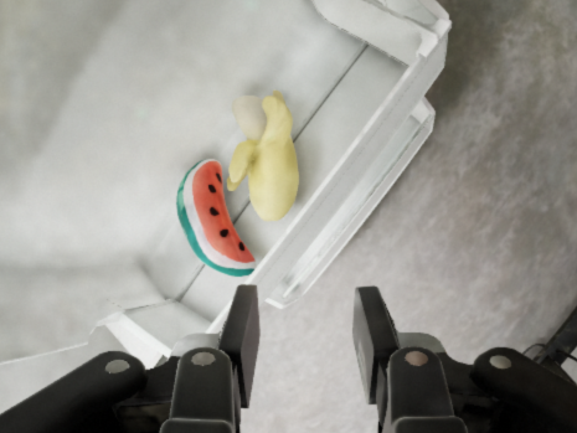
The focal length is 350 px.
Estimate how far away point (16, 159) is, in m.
0.19
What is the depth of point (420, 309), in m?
0.80
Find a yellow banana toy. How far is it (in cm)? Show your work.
Pixel: (278, 178)
Endpoints: (263, 99), (263, 219)
Apparent size = 219 − 99 = 120 px
Actual size ≈ 11.1 cm
Depth = focal length × actual size / apparent size = 350 × 11.1 / 120 = 32.4 cm
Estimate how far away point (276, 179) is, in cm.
31.0
